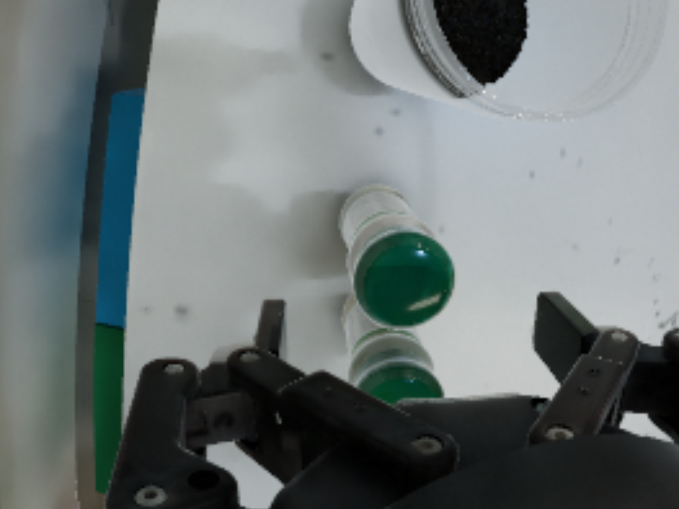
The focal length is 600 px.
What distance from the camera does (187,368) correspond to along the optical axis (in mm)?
140

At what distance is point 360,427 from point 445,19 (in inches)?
6.30

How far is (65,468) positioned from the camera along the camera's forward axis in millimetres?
918

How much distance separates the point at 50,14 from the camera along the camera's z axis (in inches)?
22.61

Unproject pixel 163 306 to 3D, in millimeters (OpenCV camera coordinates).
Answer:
(-98, 30, 326)

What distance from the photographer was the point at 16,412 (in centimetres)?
68.1

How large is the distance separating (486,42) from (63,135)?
2.112 feet

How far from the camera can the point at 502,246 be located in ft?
1.07

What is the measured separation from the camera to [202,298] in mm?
326

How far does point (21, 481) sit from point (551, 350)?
789 mm

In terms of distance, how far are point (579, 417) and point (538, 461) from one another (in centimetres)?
4.7

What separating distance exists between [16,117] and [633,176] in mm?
574

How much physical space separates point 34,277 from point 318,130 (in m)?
0.55

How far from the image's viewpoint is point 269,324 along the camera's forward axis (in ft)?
0.56

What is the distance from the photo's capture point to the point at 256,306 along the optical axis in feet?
1.08

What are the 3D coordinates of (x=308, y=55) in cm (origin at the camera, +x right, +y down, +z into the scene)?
(-1.5, -9.9, 28.8)

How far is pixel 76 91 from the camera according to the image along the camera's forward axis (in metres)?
0.71

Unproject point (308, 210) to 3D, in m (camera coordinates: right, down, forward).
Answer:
(-0.016, -0.023, 0.313)
